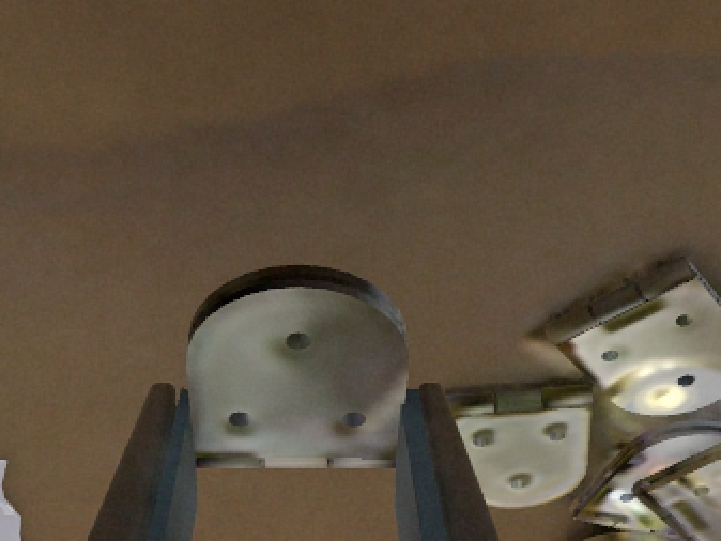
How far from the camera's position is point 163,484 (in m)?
0.158

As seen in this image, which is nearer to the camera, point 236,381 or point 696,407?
point 236,381

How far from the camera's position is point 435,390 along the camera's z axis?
182mm

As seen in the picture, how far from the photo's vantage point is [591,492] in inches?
11.73

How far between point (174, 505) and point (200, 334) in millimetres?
24

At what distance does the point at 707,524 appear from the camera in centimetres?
29.3

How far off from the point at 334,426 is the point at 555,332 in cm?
8.4

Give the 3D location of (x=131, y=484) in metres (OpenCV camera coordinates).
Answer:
(-0.030, 0.028, 0.155)

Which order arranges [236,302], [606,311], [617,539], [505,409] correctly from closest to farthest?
[236,302] → [606,311] → [505,409] → [617,539]

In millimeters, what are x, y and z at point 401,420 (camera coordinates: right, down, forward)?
(6, 22, 179)

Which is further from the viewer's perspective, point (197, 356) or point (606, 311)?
point (606, 311)

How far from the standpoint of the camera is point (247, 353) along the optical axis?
170 millimetres

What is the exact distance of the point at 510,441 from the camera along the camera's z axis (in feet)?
0.911

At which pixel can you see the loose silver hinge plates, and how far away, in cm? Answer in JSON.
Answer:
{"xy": [660, 443], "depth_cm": 28.0}

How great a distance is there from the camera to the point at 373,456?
0.188 m

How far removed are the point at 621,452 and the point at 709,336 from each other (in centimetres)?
4.7

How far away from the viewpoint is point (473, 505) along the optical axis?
152 mm

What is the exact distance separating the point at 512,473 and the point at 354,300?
0.137 m
